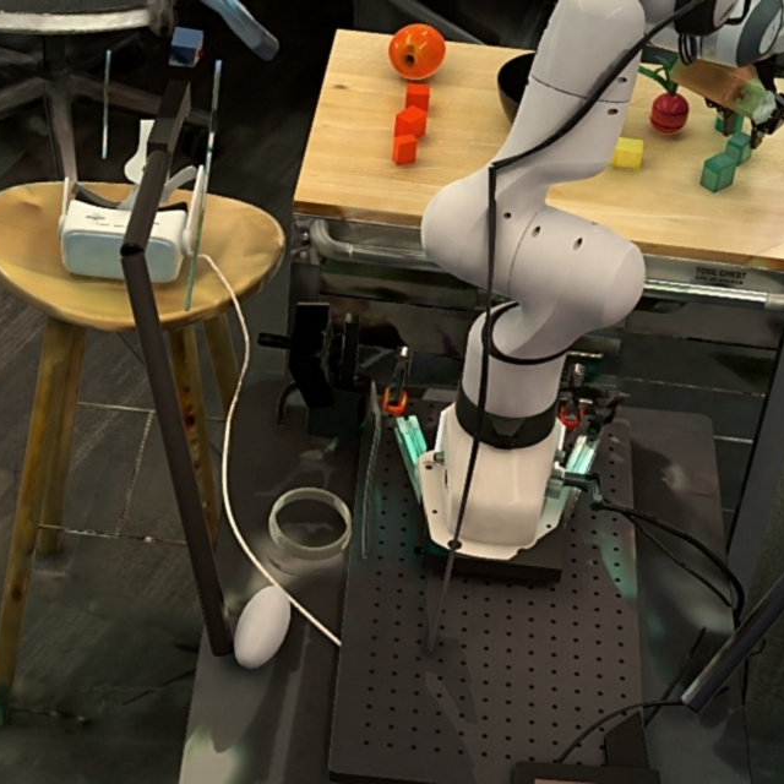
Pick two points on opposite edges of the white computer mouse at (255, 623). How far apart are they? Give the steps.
Actual size: about 5.3 cm
Opposite edges: (240, 616), (283, 637)
Size in the image = sqrt((283 - 240)^2 + (637 - 616)^2) = 48 px
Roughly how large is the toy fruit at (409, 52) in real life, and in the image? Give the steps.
Actual size: about 8.2 cm
Opposite edges: (388, 52), (445, 52)
Size in the image = 445 - 388 = 57 px
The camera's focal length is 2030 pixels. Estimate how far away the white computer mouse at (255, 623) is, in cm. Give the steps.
Depth = focal length * actual size / size in the image = 2030 * 5.3 / 48 = 224.1 cm
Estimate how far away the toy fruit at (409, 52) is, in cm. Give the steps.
Depth = focal length * actual size / size in the image = 2030 * 8.2 / 57 = 292.0 cm
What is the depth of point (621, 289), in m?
2.148
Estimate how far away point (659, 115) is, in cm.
280.7
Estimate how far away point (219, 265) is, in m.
2.738
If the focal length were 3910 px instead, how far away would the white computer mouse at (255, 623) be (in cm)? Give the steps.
Depth = focal length * actual size / size in the image = 3910 * 5.3 / 48 = 431.7 cm
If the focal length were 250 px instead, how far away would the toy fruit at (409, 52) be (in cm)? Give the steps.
Depth = focal length * actual size / size in the image = 250 * 8.2 / 57 = 36.0 cm
